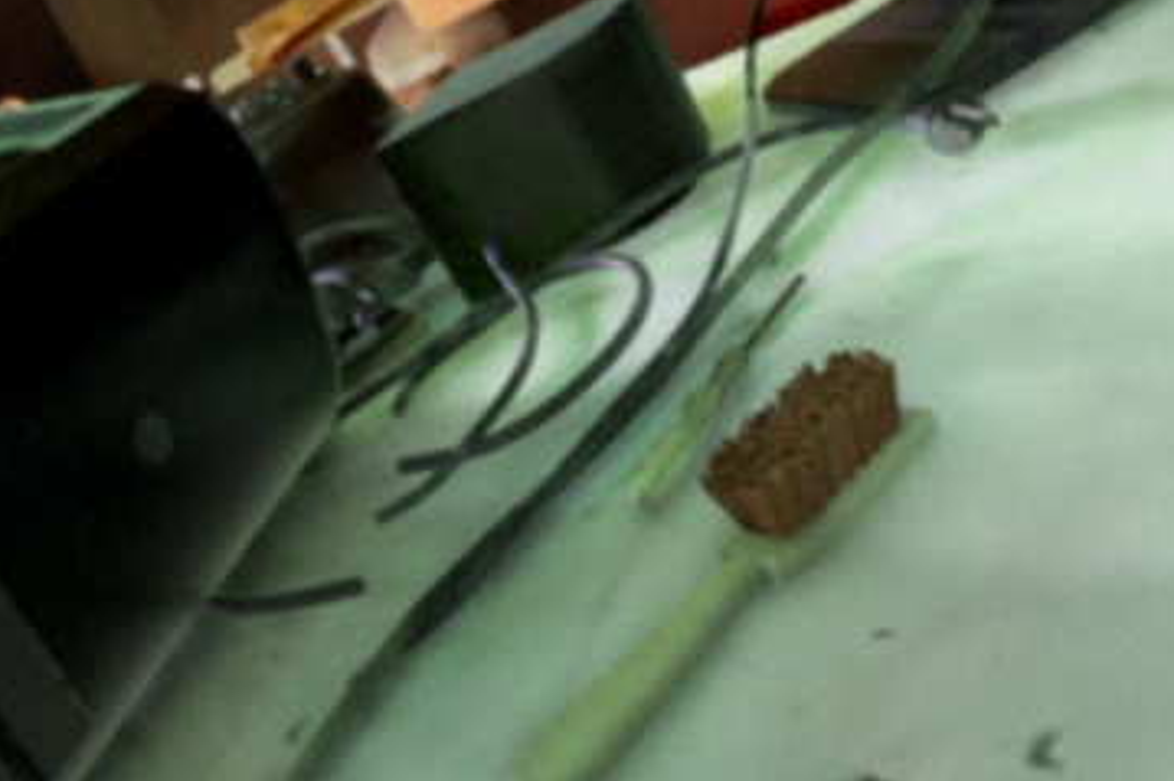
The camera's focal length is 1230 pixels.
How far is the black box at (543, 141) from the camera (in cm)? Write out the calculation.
Actual span ≈ 15.8 cm
Edges: (415, 223), (672, 60)
Apparent span = √((672 - 415)² + (223 - 60)²) = 304 px
Depth = focal length · actual span / apparent span = 1230 · 15.8 / 304 = 63.9 cm
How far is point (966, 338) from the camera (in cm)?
36.9
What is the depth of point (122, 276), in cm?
42.0
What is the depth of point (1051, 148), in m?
0.451
